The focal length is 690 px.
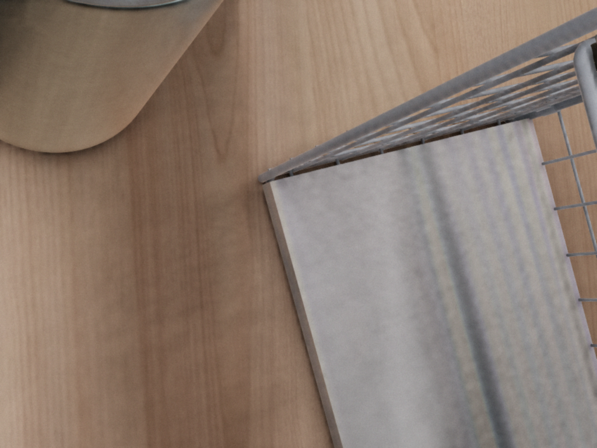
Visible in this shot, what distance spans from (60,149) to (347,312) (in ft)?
0.47

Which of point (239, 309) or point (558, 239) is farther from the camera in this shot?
point (558, 239)

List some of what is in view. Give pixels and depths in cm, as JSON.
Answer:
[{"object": "wire rack", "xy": [500, 63], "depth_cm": 16.0}]

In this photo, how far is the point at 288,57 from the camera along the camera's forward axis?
332mm

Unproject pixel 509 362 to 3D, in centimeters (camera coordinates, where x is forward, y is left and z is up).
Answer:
(34.5, -10.6, -6.9)

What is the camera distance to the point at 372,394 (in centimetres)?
31.4

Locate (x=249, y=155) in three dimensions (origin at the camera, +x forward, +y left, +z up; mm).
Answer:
(320, 23, 32)

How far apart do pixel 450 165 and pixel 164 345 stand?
0.536 ft

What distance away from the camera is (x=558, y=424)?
1.159 feet

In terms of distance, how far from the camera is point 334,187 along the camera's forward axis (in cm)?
31.7

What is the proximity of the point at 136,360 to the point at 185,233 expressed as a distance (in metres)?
0.06

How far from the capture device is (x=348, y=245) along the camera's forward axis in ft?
1.04

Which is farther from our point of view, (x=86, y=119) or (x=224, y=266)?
(x=224, y=266)

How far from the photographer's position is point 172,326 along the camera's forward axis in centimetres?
29.9

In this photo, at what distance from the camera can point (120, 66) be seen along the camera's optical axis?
0.18 m

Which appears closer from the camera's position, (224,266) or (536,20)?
(224,266)

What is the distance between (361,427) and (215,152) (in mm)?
141

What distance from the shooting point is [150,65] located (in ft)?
0.62
